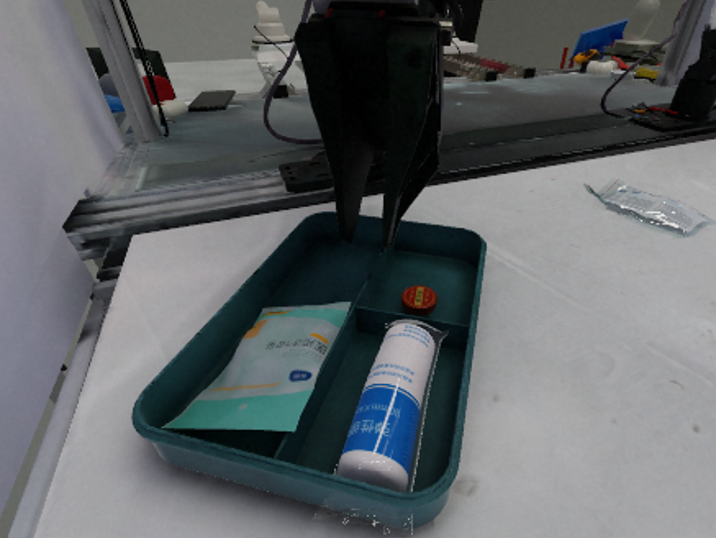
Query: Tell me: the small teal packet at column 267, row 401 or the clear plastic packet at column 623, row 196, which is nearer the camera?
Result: the small teal packet
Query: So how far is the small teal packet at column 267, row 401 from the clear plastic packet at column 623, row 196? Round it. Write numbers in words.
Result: forty-one centimetres
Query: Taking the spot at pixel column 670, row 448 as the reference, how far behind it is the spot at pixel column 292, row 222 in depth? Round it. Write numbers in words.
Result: twenty-two centimetres
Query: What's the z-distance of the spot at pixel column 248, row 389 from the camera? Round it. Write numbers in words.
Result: twenty-one centimetres
